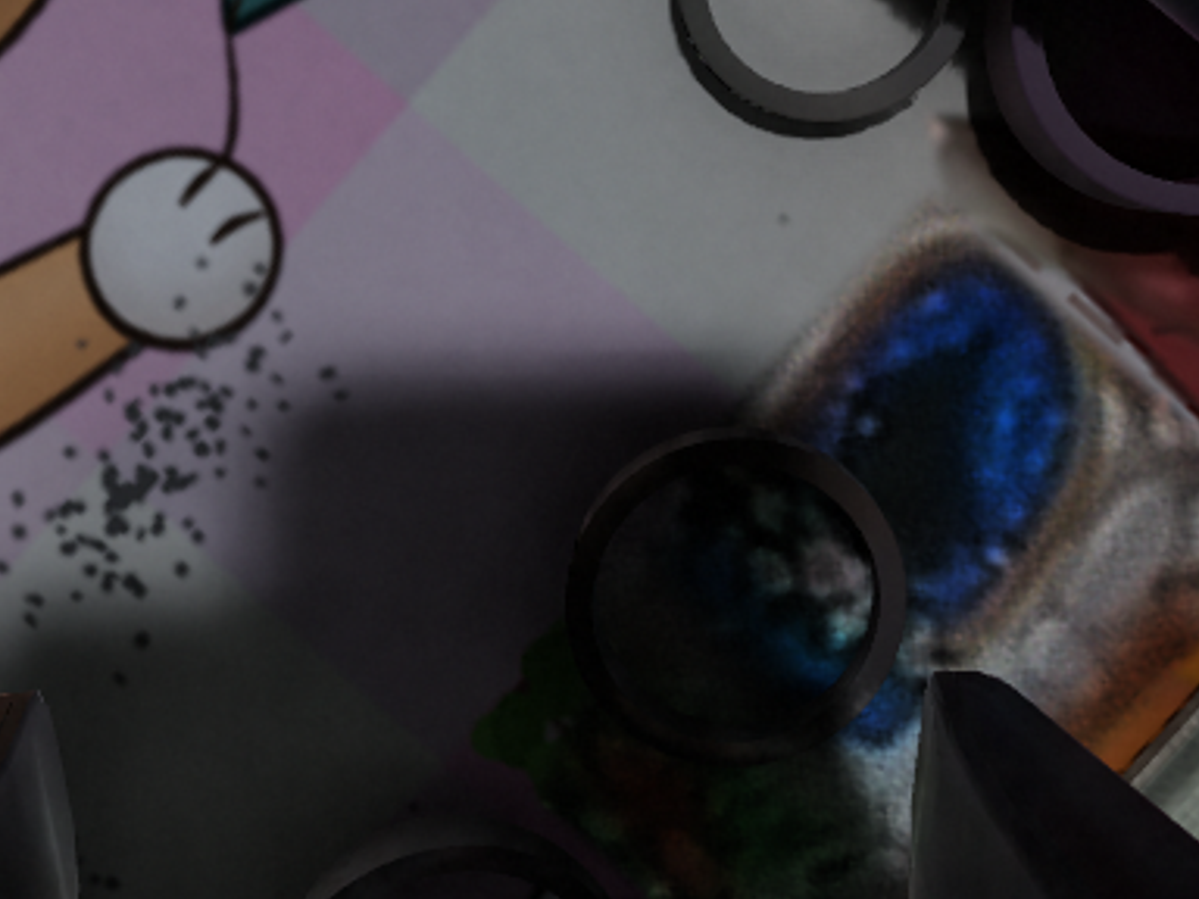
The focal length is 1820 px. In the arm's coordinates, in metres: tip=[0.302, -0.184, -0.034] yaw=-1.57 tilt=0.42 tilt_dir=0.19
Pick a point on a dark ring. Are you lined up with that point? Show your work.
Dark ring: at (800, 722)
Spot straight below the gripper: (529, 588)
Offset right in the image ≈ 0.021 m
Offset up in the image ≈ -0.010 m
Image right, in the arm's axes = (cos(yaw), sin(yaw)) = (cos(-1.57), sin(-1.57)) = (0.001, -1.000)
Image up, in the arm's axes = (-sin(yaw), cos(yaw)) = (1.000, 0.001)
Move = offset right * image right + offset up * image up = 0.021 * (0.001, -1.000) + (-0.010) * (1.000, 0.001) = (-0.010, -0.021) m
Goal = tip + move = (0.302, -0.184) + (-0.010, -0.021) = (0.292, -0.205) m
Distance to move = sqrt((-0.010)^2 + (-0.021)^2) = 0.023 m
Lined up (within 0.02 m)? 0.023 >= 0.02, so no
